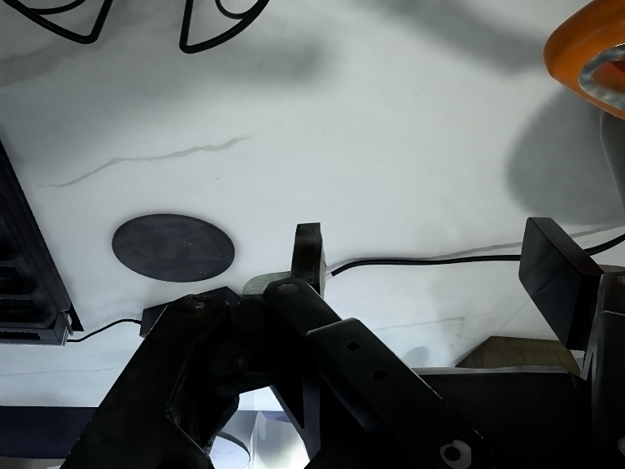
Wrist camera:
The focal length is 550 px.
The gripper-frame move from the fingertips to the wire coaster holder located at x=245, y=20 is two inches to the left, two inches up and four inches forward.
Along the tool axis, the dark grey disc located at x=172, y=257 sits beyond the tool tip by twelve inches.
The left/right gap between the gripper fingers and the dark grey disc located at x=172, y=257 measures seven inches to the left.
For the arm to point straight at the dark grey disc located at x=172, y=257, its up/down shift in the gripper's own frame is seven inches down.
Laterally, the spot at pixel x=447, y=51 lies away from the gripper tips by two inches to the right.
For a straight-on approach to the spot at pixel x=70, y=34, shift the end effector five inches to the left and two inches up.
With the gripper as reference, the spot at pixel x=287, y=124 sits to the left.
